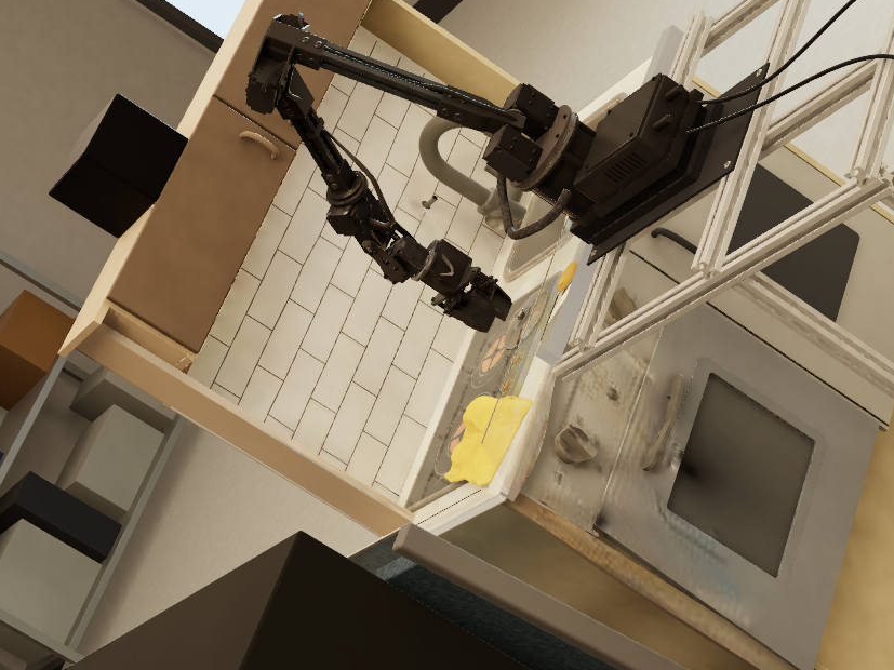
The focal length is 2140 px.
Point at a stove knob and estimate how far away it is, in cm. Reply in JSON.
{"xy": [574, 439], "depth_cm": 227.4}
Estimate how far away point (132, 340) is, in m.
2.325
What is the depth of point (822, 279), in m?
2.563
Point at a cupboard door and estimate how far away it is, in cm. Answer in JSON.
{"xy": [229, 164], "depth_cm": 240.6}
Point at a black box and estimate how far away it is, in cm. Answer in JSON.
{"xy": [130, 177], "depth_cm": 233.9}
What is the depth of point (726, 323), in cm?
246.6
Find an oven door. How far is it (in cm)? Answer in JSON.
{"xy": [761, 504], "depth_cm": 240.1}
